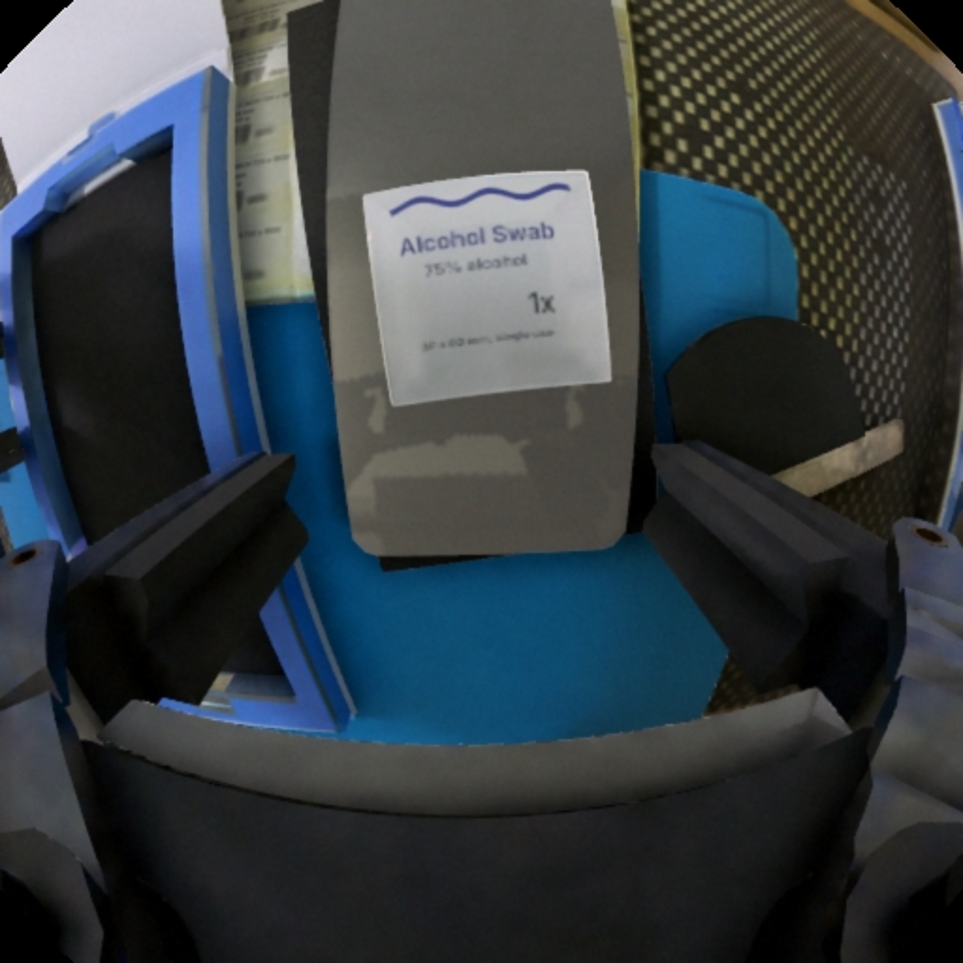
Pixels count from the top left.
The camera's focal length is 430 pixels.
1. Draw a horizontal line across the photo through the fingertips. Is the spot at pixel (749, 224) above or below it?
The spot at pixel (749, 224) appears above the fingertips in the photo.
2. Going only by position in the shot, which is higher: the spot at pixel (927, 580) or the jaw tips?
The jaw tips are higher in the shot.
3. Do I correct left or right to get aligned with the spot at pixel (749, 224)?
Right, judging by the image.
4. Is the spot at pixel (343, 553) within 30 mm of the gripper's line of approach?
No.
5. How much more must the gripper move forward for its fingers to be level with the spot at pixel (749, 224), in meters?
Approximately 0.006 m.
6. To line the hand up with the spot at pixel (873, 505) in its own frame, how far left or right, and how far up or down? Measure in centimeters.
The alignment correction needed for the spot at pixel (873, 505) in the end effector's frame is 15.7 cm to the right and 1.6 cm down.
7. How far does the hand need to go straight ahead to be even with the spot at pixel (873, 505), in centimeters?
The spot at pixel (873, 505): 0.8 cm.
